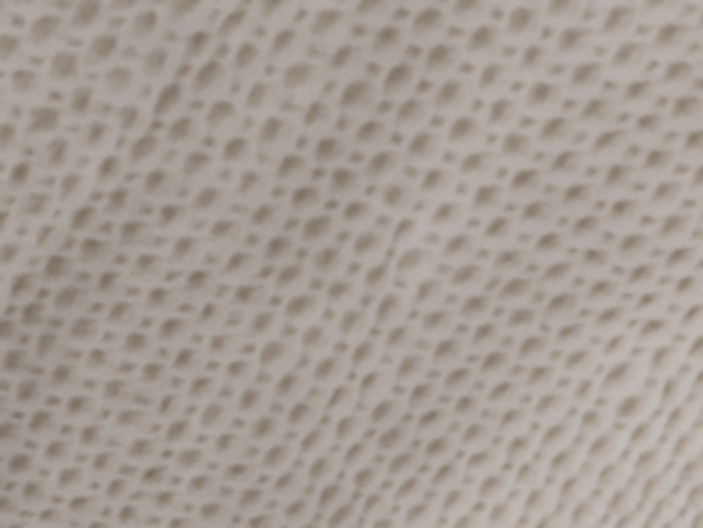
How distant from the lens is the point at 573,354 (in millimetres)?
319

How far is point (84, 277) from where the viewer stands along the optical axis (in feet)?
0.962

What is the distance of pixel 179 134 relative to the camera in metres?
0.283

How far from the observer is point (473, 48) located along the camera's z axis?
28.4cm

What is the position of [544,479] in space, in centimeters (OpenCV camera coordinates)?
(2.8, 3.2, 33.3)

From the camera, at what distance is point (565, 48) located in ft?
0.939

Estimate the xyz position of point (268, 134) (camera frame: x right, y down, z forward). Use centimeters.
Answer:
(-1.1, -1.6, 28.5)

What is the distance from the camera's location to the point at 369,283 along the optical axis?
30.3 centimetres

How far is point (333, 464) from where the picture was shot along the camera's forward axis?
0.322 meters

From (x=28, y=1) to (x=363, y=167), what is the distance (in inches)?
2.00

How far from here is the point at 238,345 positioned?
0.305m

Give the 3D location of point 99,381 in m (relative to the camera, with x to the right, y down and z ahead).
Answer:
(-0.034, 0.016, 0.305)

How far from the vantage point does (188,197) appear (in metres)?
0.289
